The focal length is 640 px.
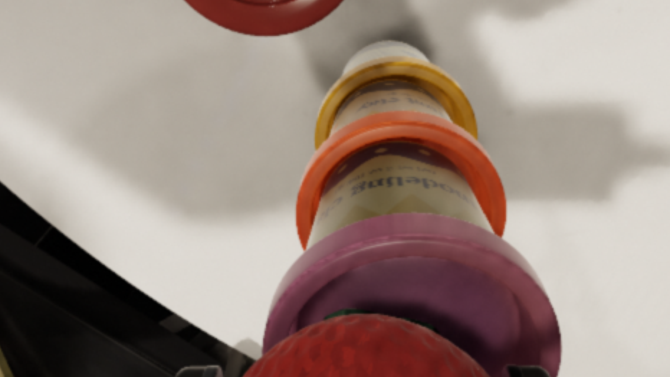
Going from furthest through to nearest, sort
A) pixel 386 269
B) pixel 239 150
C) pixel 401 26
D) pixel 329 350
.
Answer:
pixel 239 150
pixel 401 26
pixel 386 269
pixel 329 350

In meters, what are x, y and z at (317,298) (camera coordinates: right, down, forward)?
(-0.003, 0.019, 0.114)

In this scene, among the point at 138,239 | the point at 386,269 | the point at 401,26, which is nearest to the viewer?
the point at 386,269

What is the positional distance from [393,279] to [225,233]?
7.07 inches

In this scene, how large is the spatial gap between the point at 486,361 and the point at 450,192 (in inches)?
1.28

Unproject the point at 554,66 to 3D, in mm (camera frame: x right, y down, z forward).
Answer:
(84, -47, 244)

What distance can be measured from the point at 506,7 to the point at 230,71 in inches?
4.19

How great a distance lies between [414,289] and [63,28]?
191 mm

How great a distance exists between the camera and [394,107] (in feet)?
0.540

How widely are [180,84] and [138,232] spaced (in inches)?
2.81

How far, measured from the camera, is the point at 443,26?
0.781 ft

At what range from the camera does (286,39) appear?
0.795 feet

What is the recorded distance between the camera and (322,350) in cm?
8.3

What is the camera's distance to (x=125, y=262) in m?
0.289

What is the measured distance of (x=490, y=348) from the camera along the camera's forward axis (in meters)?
0.117

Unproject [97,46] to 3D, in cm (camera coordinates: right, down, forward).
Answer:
(-9.0, -5.4, 24.6)

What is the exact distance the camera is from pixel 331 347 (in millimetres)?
83

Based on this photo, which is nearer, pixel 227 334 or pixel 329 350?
pixel 329 350

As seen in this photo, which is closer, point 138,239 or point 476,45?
point 476,45

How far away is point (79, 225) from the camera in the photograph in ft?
0.923

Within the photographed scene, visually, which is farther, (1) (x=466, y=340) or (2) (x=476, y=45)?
(2) (x=476, y=45)

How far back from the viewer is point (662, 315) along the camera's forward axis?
294 mm

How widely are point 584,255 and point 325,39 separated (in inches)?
5.79
